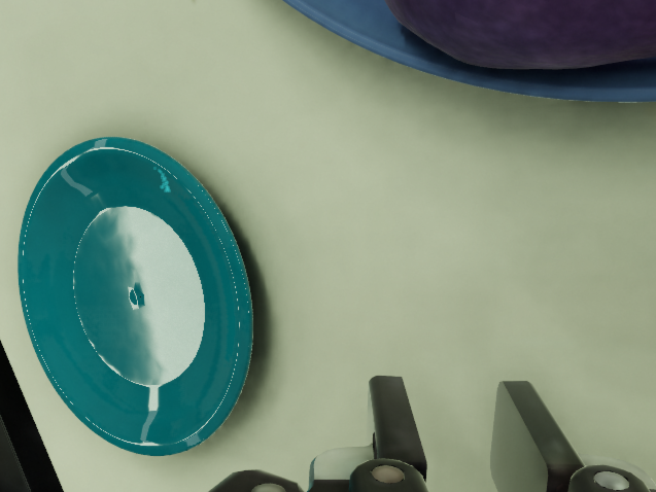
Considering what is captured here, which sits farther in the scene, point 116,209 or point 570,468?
point 116,209

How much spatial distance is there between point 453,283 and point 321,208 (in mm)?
41

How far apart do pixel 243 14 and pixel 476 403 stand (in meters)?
0.119

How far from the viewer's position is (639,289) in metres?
0.179

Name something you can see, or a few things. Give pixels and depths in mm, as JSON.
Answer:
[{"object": "small teal plate", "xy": [172, 322], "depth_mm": 244}]

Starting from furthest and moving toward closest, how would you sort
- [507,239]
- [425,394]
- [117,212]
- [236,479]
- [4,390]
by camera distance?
[4,390]
[117,212]
[425,394]
[507,239]
[236,479]

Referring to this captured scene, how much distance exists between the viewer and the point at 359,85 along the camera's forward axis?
0.667 feet

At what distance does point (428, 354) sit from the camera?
20.9cm

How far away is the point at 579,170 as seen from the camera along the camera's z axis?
18.1 centimetres

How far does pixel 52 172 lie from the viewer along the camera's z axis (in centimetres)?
25.4

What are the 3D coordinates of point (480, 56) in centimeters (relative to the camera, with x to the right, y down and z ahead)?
(2.6, -3.2, 13.7)

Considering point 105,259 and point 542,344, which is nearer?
point 542,344

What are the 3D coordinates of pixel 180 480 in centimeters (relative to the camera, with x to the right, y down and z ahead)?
(-4.9, 7.8, 26.7)

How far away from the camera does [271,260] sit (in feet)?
0.751

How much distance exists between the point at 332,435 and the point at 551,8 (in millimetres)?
147

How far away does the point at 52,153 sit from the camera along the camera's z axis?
0.869 feet

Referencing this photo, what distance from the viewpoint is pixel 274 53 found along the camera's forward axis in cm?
21.4

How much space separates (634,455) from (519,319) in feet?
0.133
